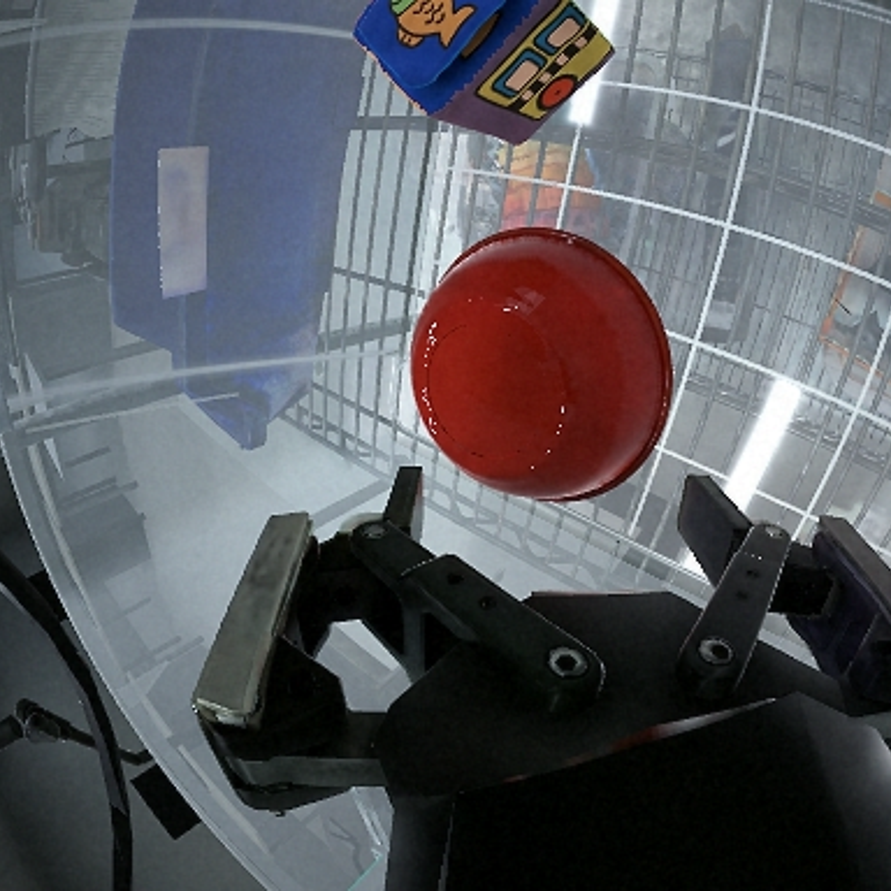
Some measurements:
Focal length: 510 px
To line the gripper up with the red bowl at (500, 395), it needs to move 15 millimeters to the left.
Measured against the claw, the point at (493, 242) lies left.
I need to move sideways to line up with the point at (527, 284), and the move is 3 millimeters to the left.
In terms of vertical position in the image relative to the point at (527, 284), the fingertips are further down.
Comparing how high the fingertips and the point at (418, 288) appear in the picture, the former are lower.
